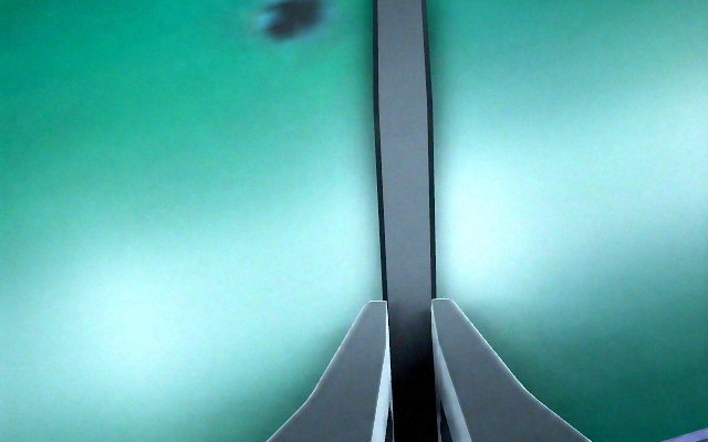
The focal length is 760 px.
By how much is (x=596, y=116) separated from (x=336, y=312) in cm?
5.3

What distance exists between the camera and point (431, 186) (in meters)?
0.12

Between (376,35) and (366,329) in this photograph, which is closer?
(366,329)

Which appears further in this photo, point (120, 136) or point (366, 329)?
point (120, 136)

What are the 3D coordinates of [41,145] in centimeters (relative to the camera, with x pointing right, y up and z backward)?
(-5.4, 1.3, -13.2)

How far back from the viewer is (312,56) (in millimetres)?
131

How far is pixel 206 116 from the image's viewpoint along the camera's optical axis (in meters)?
0.13

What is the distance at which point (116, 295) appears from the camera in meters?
0.13

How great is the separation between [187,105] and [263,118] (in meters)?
0.01

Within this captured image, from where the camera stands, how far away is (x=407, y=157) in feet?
0.40

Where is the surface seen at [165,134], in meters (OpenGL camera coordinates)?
(-0.032, 0.015, -0.130)

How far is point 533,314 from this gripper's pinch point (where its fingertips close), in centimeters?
2.0

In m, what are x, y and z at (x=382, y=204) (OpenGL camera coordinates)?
(0.004, 0.003, -0.120)

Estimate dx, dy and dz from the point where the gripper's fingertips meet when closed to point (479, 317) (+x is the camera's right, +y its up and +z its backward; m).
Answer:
(0.011, 0.002, -0.004)

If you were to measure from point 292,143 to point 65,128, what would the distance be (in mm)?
40

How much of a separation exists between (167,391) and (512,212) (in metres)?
0.06

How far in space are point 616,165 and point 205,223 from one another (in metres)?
0.07

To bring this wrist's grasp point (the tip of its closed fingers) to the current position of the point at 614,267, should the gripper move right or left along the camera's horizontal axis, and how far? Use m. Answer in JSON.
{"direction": "right", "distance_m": 0.033}

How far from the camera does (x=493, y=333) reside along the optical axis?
12.1 centimetres

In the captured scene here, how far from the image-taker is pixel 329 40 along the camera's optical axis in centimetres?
13.1

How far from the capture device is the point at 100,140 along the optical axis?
13.1 centimetres

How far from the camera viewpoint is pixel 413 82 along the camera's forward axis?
12.2cm

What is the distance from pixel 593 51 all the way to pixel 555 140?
17mm
